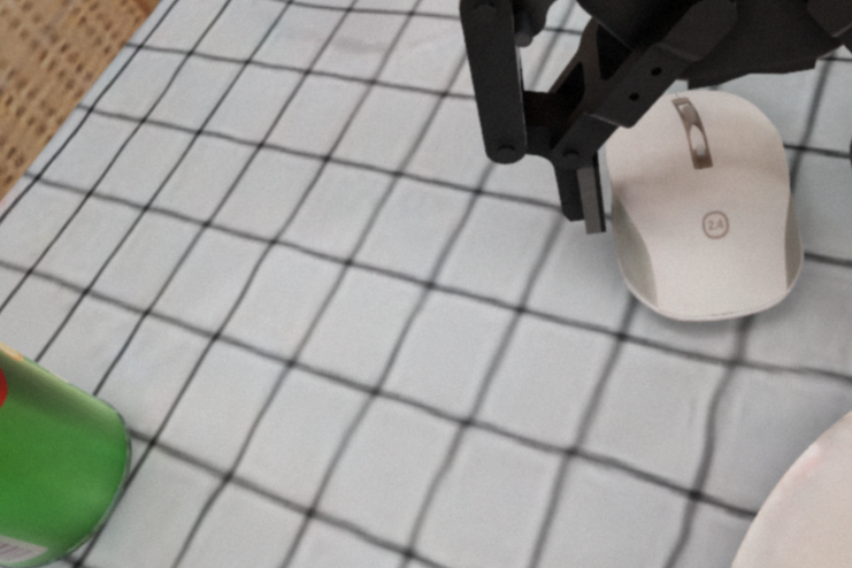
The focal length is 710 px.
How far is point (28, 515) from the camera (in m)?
0.23
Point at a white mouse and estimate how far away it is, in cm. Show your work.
Pixel: (726, 212)
Endpoints: (611, 221), (790, 191)
Size in pixels = sqrt((790 - 611)^2 + (221 - 191)^2) = 181 px
True size ≈ 5.8 cm
Distance = focal length * true size / size in pixels = 710 * 5.8 / 181 = 22.8 cm
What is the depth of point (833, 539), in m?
0.18
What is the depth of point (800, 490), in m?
0.18
